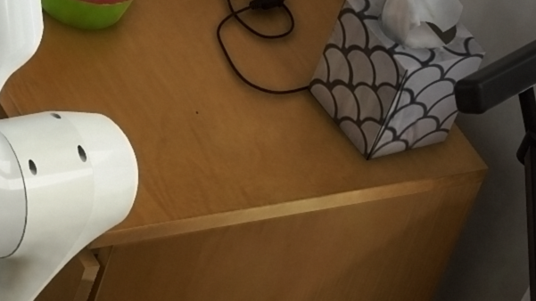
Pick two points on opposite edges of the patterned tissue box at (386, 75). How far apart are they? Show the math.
Physical size ≈ 17.9 cm
Edge pixels: (330, 118), (459, 20)
Apparent size = √((459 - 330)² + (118 - 20)²) = 162 px
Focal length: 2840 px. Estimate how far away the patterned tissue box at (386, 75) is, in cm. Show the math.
Distance from the camera = focal length × physical size / apparent size = 2840 × 17.9 / 162 = 313.8 cm
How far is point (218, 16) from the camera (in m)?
3.100
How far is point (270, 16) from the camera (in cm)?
312.2
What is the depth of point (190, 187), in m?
2.875
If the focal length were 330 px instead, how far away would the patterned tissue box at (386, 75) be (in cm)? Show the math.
Distance from the camera = focal length × physical size / apparent size = 330 × 17.9 / 162 = 36.5 cm
